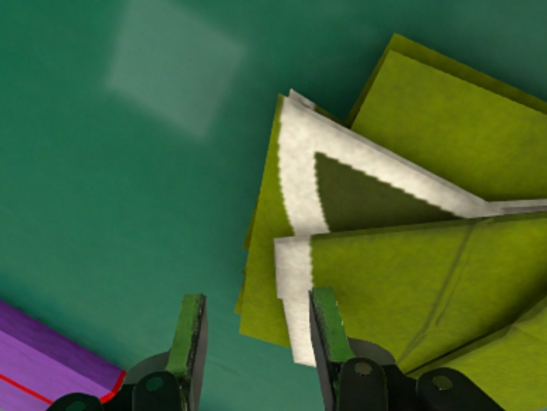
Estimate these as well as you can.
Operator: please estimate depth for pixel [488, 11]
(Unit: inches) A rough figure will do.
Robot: 5 inches
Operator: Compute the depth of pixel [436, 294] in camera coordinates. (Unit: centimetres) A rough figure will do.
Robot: 15 centimetres
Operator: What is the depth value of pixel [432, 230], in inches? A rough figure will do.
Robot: 5 inches
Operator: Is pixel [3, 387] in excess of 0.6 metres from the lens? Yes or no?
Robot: no
